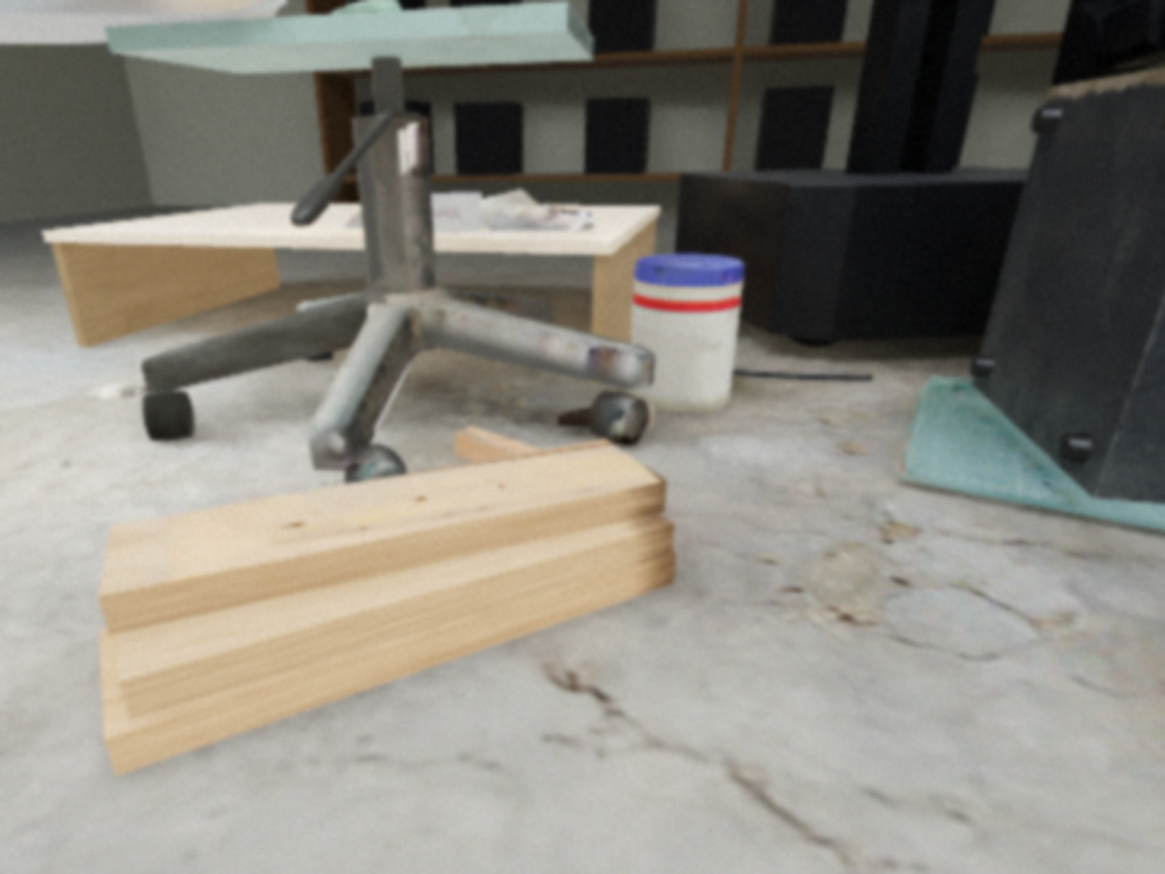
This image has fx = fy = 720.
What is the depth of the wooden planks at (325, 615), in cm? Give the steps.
Real span ≈ 35.1 cm
Edges: (117, 678), (660, 515)
Span in pixels = sqrt((660 - 117)^2 + (678 - 515)^2) = 567 px
Depth = focal length * real span / span in pixels = 720 * 35.1 / 567 = 44.6 cm
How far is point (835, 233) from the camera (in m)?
0.984
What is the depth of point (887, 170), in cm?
120.0
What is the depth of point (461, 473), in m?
0.534
